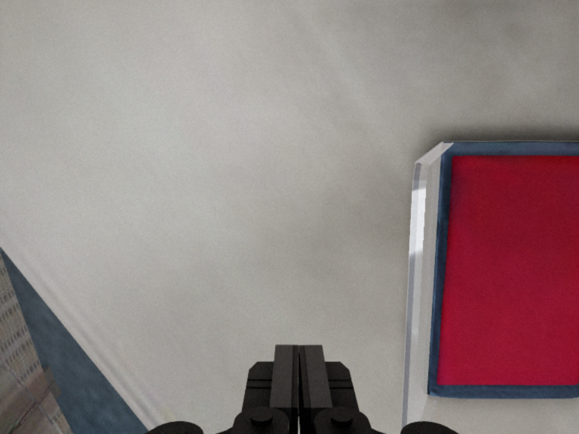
**What's the z-distance of point <463, 282> from the camera?
A) 278 millimetres
B) 411 millimetres**
A

**From where this photo was taken, how far away is point <558, 345>?
A) 99 millimetres
B) 59 millimetres
C) 286 millimetres
D) 168 millimetres**
C

**Need depth of point <565, 252> from the camera.
A) 275 millimetres
B) 154 millimetres**
A

**in the picture how much farther away point <533, 252> is than point <279, 420>
A) 145 millimetres
B) 270 millimetres
C) 42 millimetres
D) 78 millimetres**
A

**Estimate the distance from the camera to point <434, 383>.
A) 291 millimetres
B) 185 millimetres**
A

**Distance of point <341, 377> from the lens?
A) 829 millimetres
B) 479 millimetres
C) 160 millimetres
D) 277 millimetres**
C

